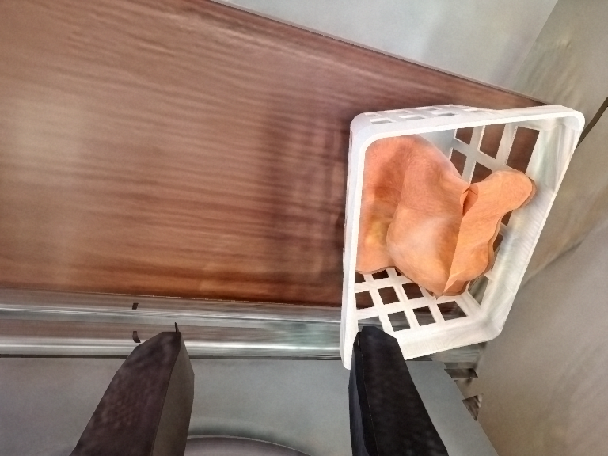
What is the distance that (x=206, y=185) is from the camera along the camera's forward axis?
0.767ft

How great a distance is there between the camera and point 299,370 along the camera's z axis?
26.9 cm

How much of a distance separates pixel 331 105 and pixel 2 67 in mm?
145

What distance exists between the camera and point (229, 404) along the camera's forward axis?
0.235 m

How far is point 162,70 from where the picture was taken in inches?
7.69

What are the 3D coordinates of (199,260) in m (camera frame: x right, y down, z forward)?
(-0.063, 0.020, 0.262)

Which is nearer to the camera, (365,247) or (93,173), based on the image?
(93,173)

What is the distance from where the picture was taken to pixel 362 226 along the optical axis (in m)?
0.254

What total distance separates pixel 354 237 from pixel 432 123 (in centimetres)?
5.8

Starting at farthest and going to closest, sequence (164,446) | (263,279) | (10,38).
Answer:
(263,279)
(10,38)
(164,446)

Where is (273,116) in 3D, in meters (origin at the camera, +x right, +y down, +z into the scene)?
(-0.015, -0.056, 0.220)

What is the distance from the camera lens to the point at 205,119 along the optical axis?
213mm

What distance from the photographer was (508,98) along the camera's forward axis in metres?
0.247

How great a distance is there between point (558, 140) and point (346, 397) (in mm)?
180

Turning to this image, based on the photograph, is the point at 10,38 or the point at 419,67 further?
the point at 419,67

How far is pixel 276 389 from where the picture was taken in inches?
9.93

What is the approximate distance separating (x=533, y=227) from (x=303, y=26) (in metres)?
0.151
